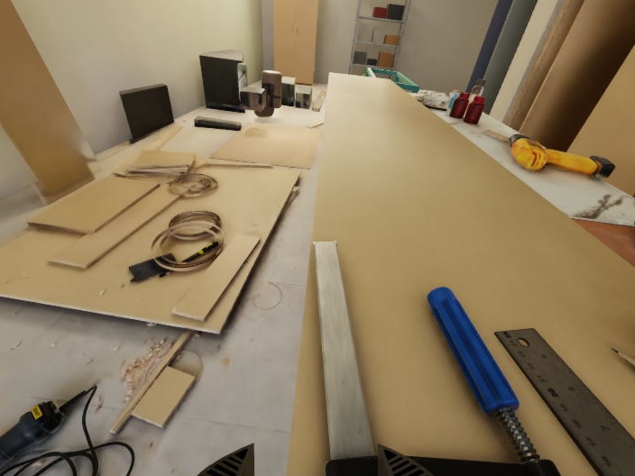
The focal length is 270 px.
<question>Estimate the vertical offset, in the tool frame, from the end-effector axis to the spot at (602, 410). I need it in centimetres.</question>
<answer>Down: 2.5 cm</answer>
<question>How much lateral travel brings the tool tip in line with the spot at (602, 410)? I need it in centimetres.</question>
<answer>Right: 20.0 cm</answer>
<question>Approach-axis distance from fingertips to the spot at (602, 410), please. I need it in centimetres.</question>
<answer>8.0 cm</answer>
